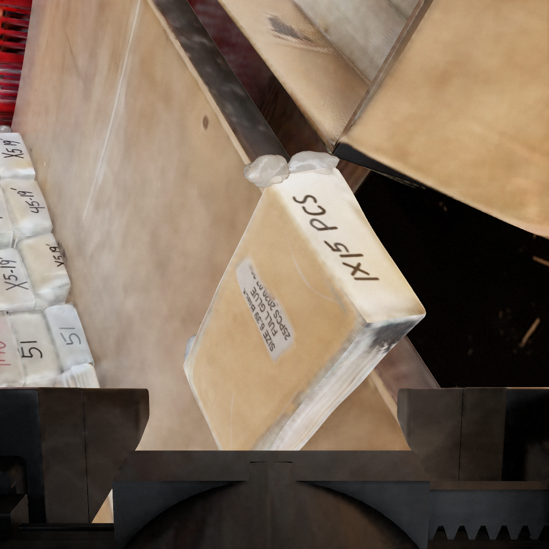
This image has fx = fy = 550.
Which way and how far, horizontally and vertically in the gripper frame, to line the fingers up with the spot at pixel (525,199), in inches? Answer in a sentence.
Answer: Aligning the claw with the spot at pixel (525,199) in the gripper frame takes 6.1 inches right and 2.7 inches up.
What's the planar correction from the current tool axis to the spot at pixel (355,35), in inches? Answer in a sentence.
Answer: The in-plane displacement from the gripper axis to the spot at pixel (355,35) amounts to 2.5 inches right and 7.6 inches up.
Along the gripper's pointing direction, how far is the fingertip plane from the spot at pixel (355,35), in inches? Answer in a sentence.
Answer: Projected onto the approach axis, the distance from the fingertips to the spot at pixel (355,35) comes to 10.6 inches.
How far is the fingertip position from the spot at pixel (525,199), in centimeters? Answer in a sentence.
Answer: The gap from the gripper tips to the spot at pixel (525,199) is around 23.4 centimeters.
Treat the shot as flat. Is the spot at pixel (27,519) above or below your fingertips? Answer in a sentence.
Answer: The spot at pixel (27,519) appears below the fingertips in the shot.
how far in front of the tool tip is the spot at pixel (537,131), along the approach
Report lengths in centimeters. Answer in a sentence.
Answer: Only counting the approach direction, the spot at pixel (537,131) is forward of the fingertip plane by 13.8 centimeters.
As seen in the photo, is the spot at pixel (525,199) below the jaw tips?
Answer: No.
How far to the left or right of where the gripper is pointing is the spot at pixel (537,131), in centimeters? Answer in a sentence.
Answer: In the left-right direction, the spot at pixel (537,131) is displaced from the claw by 15.0 centimeters right.
